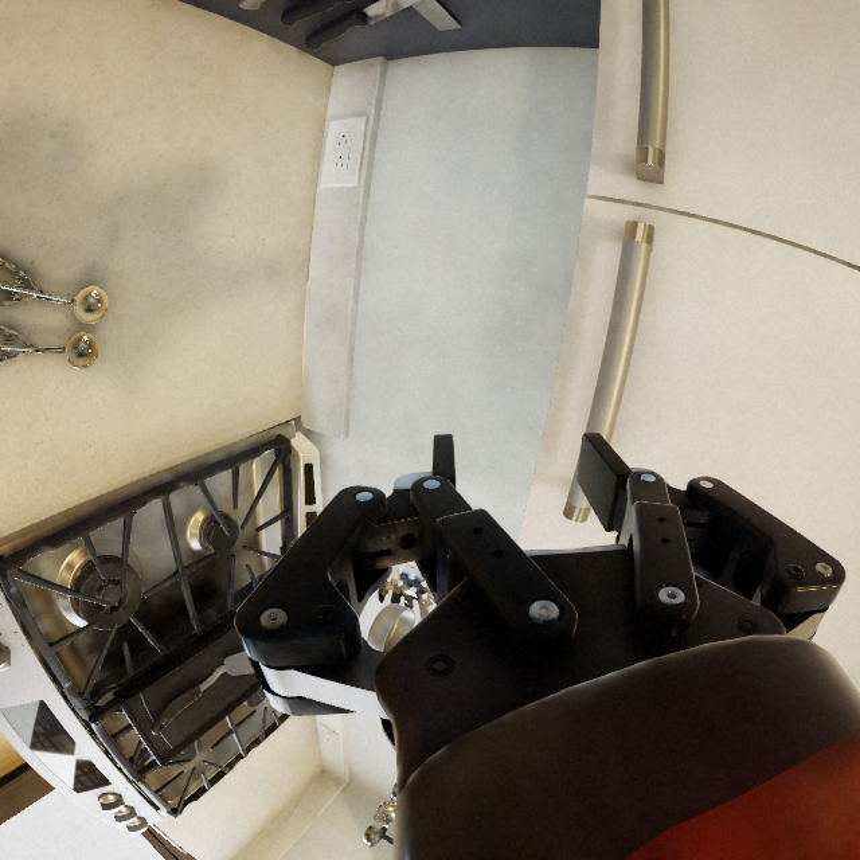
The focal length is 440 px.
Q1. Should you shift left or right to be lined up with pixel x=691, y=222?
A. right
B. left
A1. A

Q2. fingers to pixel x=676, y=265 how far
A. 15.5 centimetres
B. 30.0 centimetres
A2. A

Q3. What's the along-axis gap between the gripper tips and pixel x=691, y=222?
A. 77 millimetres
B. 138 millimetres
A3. A

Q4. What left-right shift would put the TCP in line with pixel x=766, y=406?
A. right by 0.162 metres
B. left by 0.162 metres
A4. A

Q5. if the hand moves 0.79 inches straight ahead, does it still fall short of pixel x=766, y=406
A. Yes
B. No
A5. A

